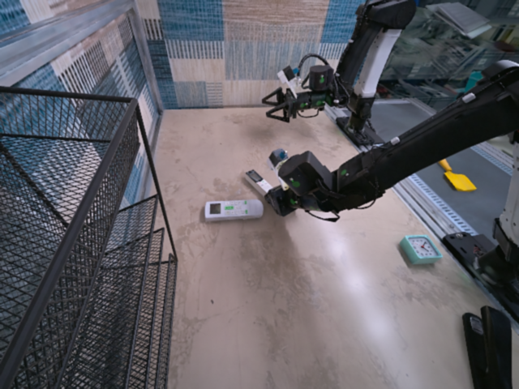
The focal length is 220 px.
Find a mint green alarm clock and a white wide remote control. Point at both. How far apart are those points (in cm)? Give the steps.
Mint green alarm clock: pixel (413, 244), depth ≈ 51.3 cm
White wide remote control: pixel (229, 213), depth ≈ 55.3 cm
Offset in the image plane ≈ 43.2 cm
Depth offset = 55.3 - 51.3 = 4.0 cm
Distance = sqrt(offset in the image plane^2 + depth offset^2) = sqrt(43.2^2 + 4.0^2) = 43.4 cm
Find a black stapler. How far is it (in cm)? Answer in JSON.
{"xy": [495, 349], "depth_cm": 35.8}
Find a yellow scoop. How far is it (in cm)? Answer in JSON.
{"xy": [462, 181], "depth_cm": 73.1}
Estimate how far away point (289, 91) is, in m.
0.77
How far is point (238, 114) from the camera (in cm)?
95.6
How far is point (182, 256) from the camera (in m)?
0.49
